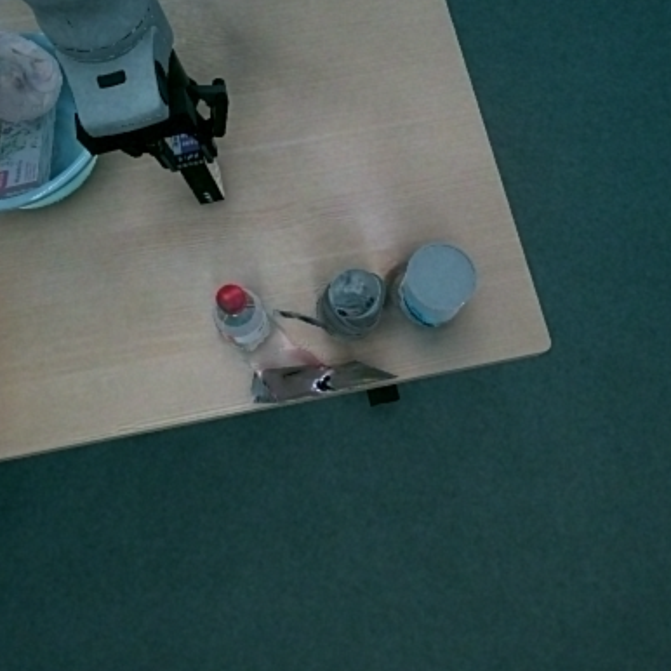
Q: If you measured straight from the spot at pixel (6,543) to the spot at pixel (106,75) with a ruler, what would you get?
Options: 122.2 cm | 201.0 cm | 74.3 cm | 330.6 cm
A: 122.2 cm
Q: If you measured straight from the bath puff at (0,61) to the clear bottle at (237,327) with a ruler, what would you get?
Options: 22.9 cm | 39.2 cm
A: 39.2 cm
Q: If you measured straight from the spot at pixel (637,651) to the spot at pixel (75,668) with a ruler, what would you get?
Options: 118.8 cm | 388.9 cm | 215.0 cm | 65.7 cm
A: 118.8 cm
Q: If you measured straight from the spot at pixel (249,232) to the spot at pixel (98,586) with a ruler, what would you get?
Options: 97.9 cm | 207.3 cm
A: 97.9 cm
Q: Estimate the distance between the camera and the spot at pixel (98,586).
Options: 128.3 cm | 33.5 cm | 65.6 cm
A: 128.3 cm
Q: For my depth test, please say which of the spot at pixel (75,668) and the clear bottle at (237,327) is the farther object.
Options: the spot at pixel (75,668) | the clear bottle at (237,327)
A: the spot at pixel (75,668)
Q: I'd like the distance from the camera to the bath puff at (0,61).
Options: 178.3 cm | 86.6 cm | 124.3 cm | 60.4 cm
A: 60.4 cm
